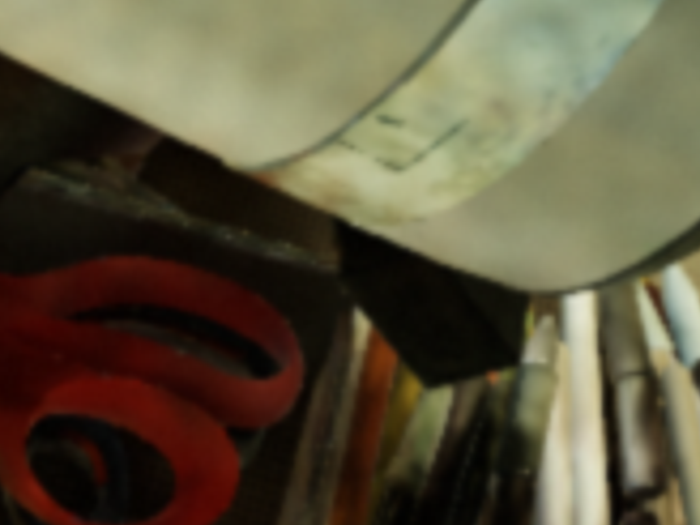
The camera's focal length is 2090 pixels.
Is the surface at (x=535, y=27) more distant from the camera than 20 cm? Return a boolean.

true

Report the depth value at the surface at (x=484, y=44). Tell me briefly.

Somewhere near 24.0 cm.

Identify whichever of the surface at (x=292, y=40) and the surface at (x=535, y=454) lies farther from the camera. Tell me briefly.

The surface at (x=535, y=454).

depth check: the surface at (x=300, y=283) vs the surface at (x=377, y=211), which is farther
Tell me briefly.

The surface at (x=300, y=283), I'd say.

